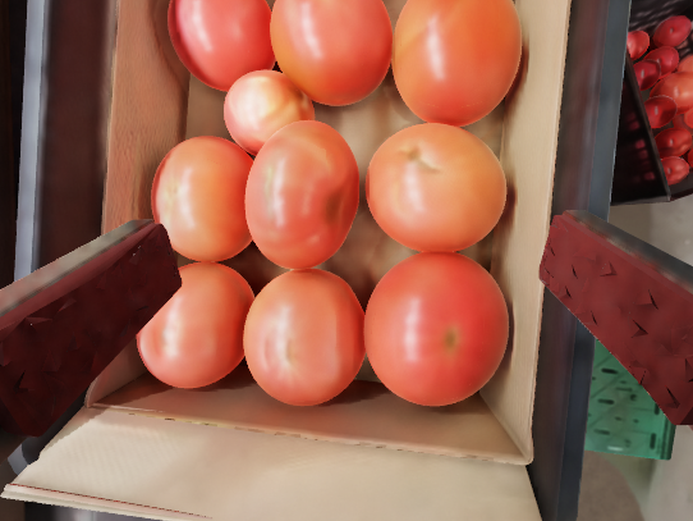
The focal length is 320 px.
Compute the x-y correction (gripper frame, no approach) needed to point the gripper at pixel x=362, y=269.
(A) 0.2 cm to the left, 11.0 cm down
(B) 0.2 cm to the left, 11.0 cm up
(A) 0.2 cm to the left, 11.0 cm down

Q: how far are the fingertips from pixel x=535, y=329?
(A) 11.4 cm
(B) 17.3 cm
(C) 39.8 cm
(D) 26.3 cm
(B) 17.3 cm

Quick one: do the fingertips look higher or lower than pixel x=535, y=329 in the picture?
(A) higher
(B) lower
(A) higher

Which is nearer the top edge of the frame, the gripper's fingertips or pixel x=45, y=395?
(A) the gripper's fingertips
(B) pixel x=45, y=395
(A) the gripper's fingertips

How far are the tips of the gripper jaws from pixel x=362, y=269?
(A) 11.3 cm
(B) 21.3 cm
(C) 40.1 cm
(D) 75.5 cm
(B) 21.3 cm

